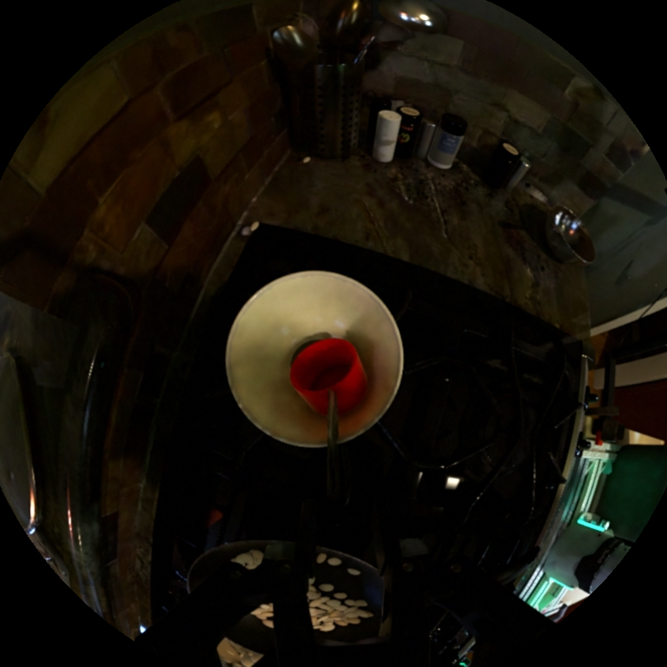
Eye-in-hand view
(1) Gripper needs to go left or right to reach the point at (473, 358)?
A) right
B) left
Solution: A) right
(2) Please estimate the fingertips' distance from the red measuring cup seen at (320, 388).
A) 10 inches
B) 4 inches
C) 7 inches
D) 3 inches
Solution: B) 4 inches
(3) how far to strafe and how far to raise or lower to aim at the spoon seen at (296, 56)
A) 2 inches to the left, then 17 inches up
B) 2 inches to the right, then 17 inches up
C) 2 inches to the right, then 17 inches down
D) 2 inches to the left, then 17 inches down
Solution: A) 2 inches to the left, then 17 inches up
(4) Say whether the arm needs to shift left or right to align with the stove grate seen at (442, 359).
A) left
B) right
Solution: B) right
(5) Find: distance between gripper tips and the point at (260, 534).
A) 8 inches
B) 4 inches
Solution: A) 8 inches
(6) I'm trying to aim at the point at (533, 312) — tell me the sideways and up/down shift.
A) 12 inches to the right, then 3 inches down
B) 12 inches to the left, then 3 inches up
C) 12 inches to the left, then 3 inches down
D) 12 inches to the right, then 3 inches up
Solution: D) 12 inches to the right, then 3 inches up
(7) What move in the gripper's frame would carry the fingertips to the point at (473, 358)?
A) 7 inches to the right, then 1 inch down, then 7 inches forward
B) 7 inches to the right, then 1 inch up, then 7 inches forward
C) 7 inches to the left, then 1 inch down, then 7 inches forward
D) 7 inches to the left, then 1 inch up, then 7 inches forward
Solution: B) 7 inches to the right, then 1 inch up, then 7 inches forward
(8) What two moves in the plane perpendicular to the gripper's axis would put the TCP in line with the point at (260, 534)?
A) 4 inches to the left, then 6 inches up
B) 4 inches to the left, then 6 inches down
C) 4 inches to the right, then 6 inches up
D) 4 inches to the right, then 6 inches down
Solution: B) 4 inches to the left, then 6 inches down
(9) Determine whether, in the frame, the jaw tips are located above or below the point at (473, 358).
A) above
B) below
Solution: B) below
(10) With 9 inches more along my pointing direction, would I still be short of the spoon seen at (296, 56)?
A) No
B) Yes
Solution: A) No
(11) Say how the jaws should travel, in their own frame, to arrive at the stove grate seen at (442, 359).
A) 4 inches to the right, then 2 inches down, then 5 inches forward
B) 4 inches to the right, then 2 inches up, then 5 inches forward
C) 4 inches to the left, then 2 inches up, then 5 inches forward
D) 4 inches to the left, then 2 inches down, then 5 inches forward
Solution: B) 4 inches to the right, then 2 inches up, then 5 inches forward
